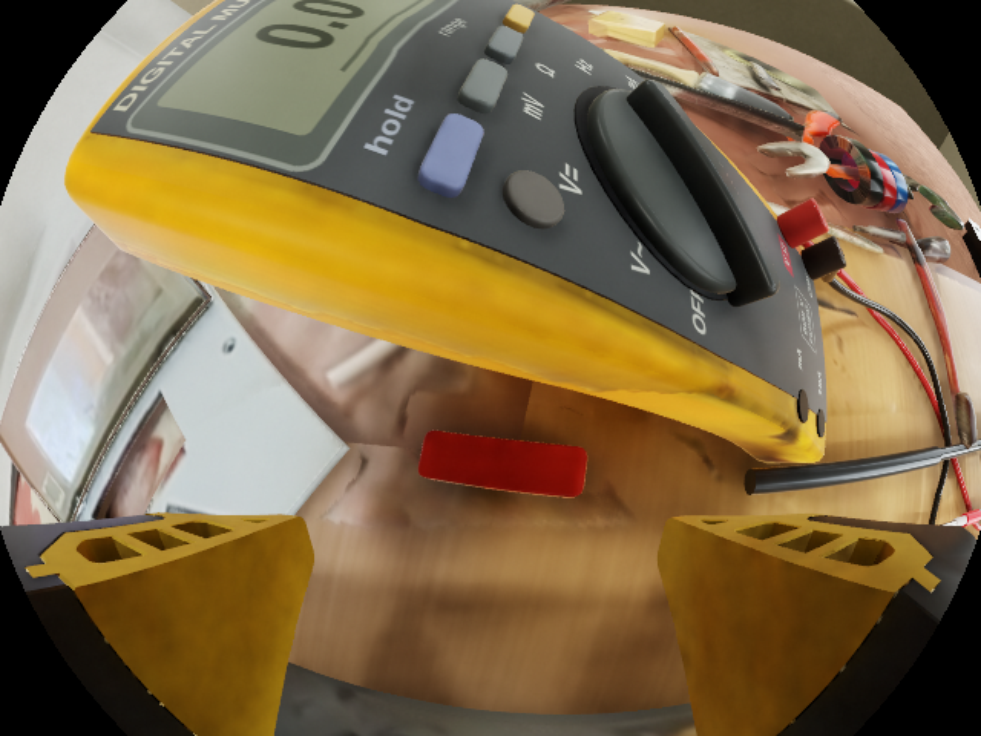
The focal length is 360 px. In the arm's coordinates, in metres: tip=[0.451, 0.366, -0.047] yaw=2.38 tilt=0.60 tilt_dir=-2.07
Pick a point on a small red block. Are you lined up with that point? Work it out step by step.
Small red block: pixel (503, 459)
Where the gripper would land if it went straight down: (507, 533)
Offset right in the image ≈ 0.001 m
Offset up in the image ≈ 0.025 m
Image right, in the arm's axes = (cos(yaw), sin(yaw)) = (cos(2.38), sin(2.38)) = (-0.724, 0.690)
Image up, in the arm's axes = (-sin(yaw), cos(yaw)) = (-0.690, -0.724)
Move = offset right × image right + offset up × image up = 0.001 × (-0.724, 0.690) + 0.025 × (-0.690, -0.724) = (-0.018, -0.017) m
Goal = tip + move = (0.451, 0.366) + (-0.018, -0.017) = (0.433, 0.349) m
Length of the move = √((-0.018)² + (-0.017)²) = 0.025 m
Lined up (within 0.02 m)? 0.025 ≥ 0.02, so no
